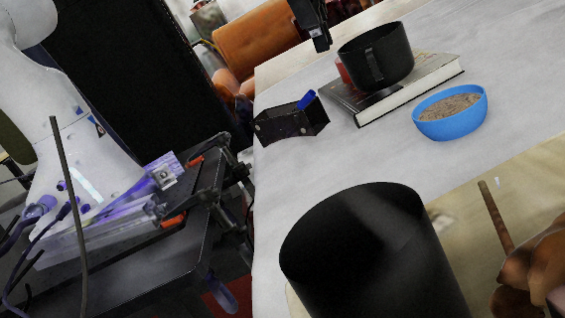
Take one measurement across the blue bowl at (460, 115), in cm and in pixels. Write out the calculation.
Physical size ~ 9.3 cm
Opposite edges: (417, 127), (487, 99)
Size in the image = sqrt((487 - 417)**2 + (127 - 99)**2) = 75 px
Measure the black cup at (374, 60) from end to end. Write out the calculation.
Physical size ~ 11.9 cm
Opposite edges: (347, 74), (408, 43)
Size in the image = sqrt((408 - 347)**2 + (74 - 43)**2) = 68 px
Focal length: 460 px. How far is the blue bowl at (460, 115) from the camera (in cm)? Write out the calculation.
Distance from the camera = focal length * physical size / size in the image = 460 * 9.3 / 75 = 57.0 cm
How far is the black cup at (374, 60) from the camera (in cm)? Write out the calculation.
Distance from the camera = focal length * physical size / size in the image = 460 * 11.9 / 68 = 80.5 cm
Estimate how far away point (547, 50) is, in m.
0.69
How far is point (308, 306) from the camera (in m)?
0.21
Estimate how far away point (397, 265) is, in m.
0.19
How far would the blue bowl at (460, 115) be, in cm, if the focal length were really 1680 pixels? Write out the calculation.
Distance from the camera = focal length * physical size / size in the image = 1680 * 9.3 / 75 = 208.3 cm
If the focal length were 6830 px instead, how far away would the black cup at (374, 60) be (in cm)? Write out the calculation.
Distance from the camera = focal length * physical size / size in the image = 6830 * 11.9 / 68 = 1195.2 cm
